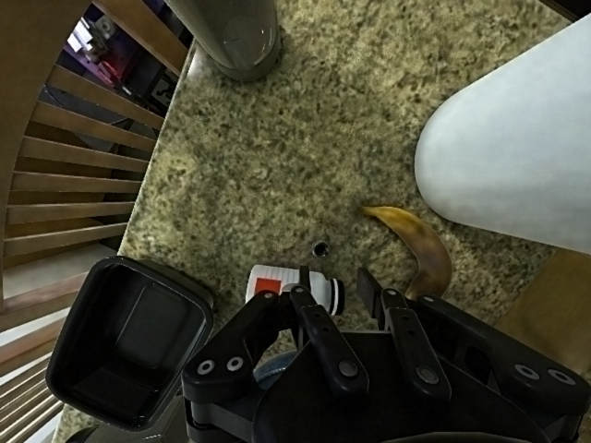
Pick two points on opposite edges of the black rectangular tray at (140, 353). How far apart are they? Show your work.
Actual size ~ 21.7 cm
Edges: (92, 416), (167, 267)
Apparent size = sqrt((167 - 92)**2 + (416 - 267)**2) = 167 px
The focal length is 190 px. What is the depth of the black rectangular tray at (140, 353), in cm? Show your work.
Distance from the camera = focal length * actual size / apparent size = 190 * 21.7 / 167 = 24.7 cm
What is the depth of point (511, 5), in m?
0.192
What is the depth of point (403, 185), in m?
0.226
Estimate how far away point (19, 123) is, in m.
0.207
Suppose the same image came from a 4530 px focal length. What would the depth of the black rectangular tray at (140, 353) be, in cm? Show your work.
Distance from the camera = focal length * actual size / apparent size = 4530 * 21.7 / 167 = 588.6 cm
